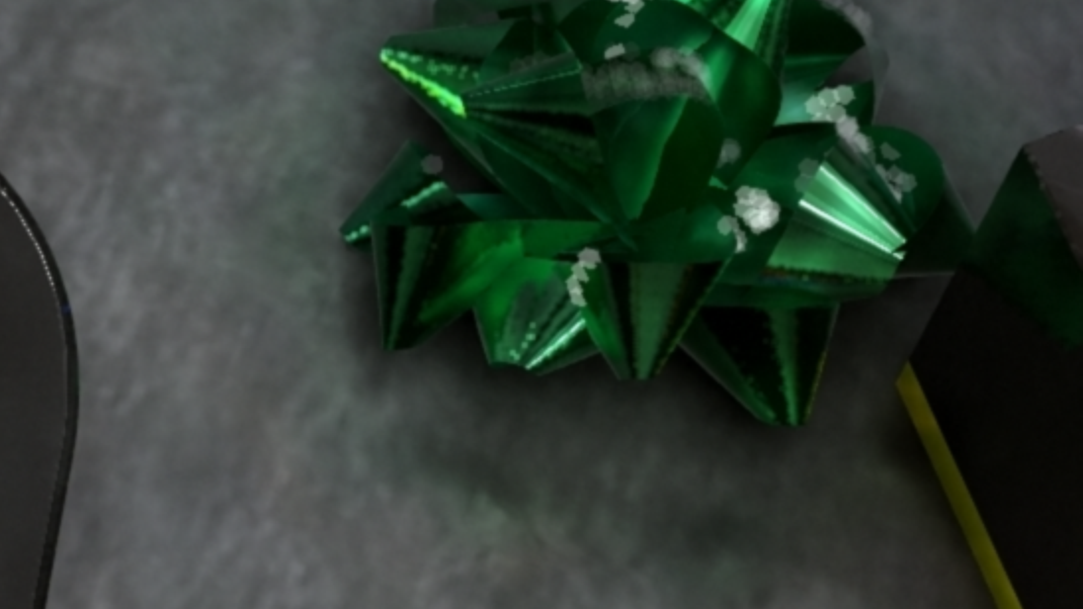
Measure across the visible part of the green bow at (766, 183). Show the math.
Physical size ≈ 6.2 cm
Opposite edges: (437, 120), (974, 223)
Size in the image = √((974 - 437)² + (223 - 120)²) = 547 px
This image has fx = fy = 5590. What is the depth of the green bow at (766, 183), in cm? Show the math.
Distance from the camera = focal length × physical size / size in the image = 5590 × 6.2 / 547 = 63.4 cm
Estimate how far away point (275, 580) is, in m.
0.629
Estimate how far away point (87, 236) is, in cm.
64.3
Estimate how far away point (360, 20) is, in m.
0.661
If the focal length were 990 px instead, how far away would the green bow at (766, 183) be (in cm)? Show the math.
Distance from the camera = focal length × physical size / size in the image = 990 × 6.2 / 547 = 11.2 cm
